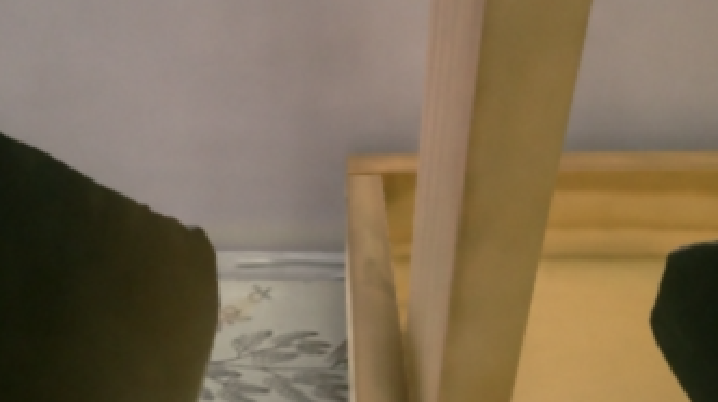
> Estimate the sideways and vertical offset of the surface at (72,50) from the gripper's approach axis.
Shift 123 mm to the left and 45 mm down.
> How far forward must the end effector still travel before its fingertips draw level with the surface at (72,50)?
Around 197 mm forward.
